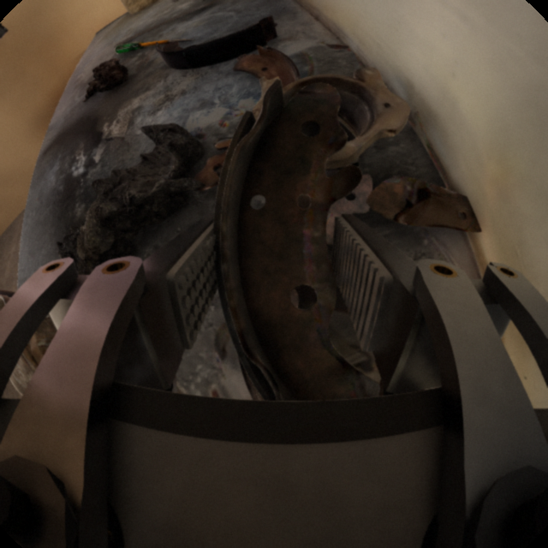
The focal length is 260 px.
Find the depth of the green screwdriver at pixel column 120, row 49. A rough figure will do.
13 inches
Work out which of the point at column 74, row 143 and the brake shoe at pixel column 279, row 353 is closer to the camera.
The brake shoe at pixel column 279, row 353
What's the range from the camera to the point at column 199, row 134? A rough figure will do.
9 inches
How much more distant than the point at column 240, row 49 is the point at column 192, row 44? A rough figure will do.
2 inches
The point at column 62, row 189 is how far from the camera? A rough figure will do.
11 inches
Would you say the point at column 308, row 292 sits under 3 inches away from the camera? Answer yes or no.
No
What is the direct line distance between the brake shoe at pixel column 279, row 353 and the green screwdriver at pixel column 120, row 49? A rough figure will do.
26 inches
